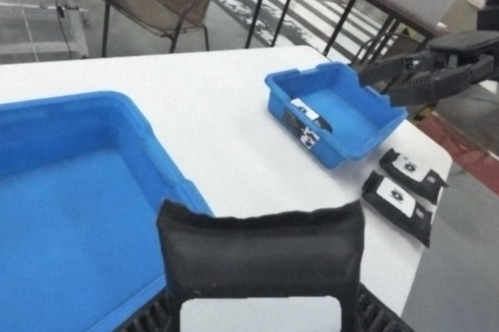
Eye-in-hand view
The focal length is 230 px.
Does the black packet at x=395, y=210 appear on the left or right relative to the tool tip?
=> right
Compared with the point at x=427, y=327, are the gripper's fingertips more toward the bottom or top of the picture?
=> top
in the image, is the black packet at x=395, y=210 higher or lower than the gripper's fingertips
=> higher
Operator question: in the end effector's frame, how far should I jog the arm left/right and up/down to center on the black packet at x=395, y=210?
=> 20.0 cm to the right and 14.8 cm down
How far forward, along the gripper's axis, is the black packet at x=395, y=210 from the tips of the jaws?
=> roughly 24.1 cm
